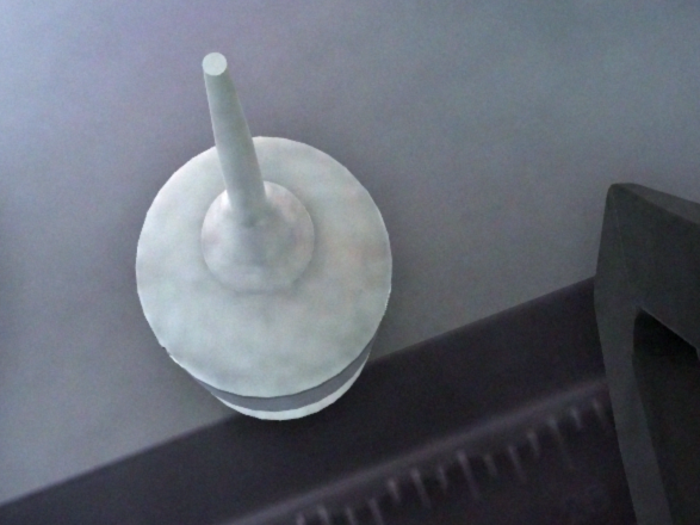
The camera is separated from the surface at (619,340) by 111 mm.
A string stretched from the pale bottle-shaped container @ (341,312) to the surface at (642,377) would measure 28 mm.
Looking through the camera, the surface at (259,317) is about 101 mm away.
The pale bottle-shaped container @ (341,312) appears at a camera distance of 103 mm.
As far as I can tell, the surface at (642,377) is 106 mm from the camera.
As far as I can tell, the surface at (681,313) is 94 mm from the camera.
The surface at (255,346) sits 102 mm from the camera.
